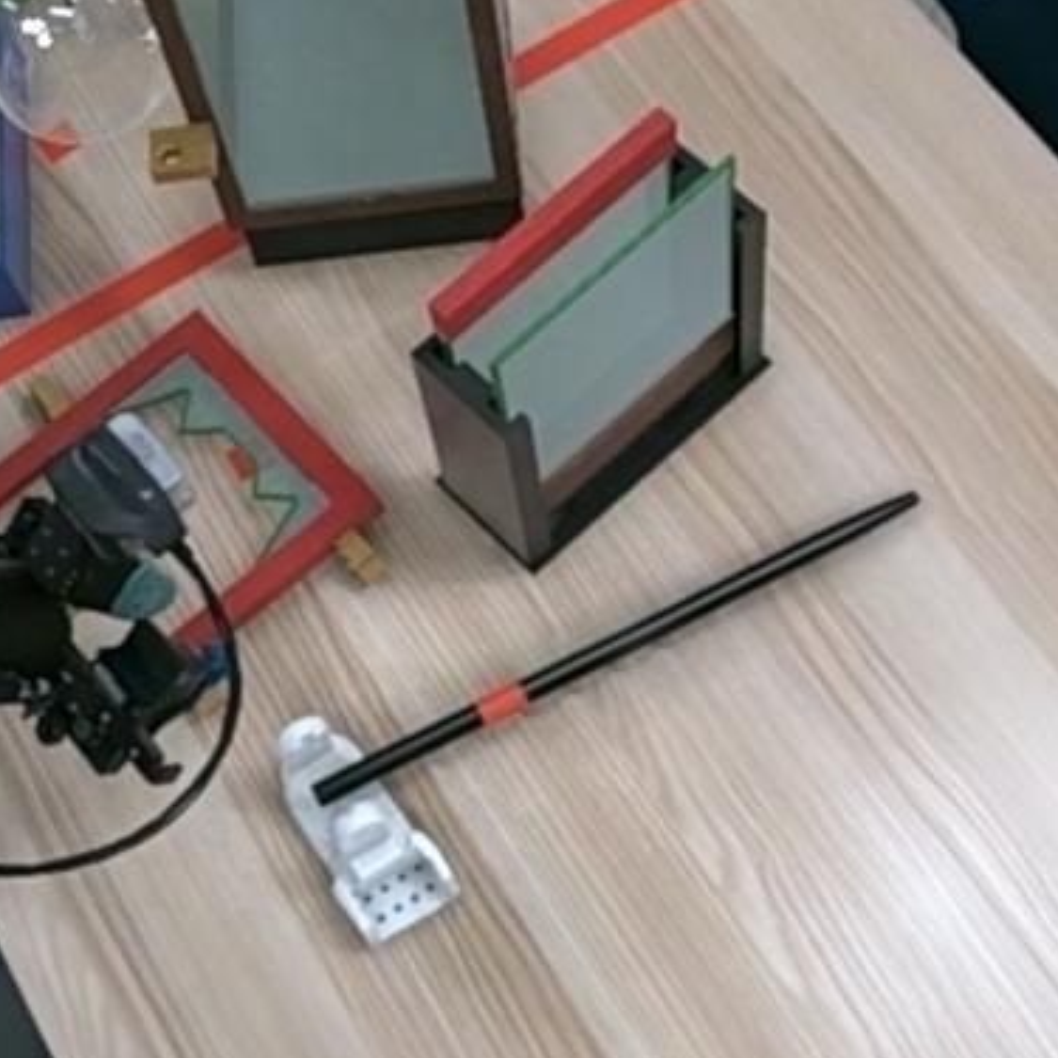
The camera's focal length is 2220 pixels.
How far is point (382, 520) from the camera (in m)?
1.026
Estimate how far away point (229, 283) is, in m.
1.096
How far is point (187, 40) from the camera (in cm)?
92.6
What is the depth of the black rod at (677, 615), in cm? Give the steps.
Physical span ≈ 29.7 cm
Edges: (313, 798), (919, 495)
Span in the image = √((919 − 313)² + (798 − 495)²) = 678 px
Distance = focal length × physical span / span in the image = 2220 × 29.7 / 678 = 97.2 cm
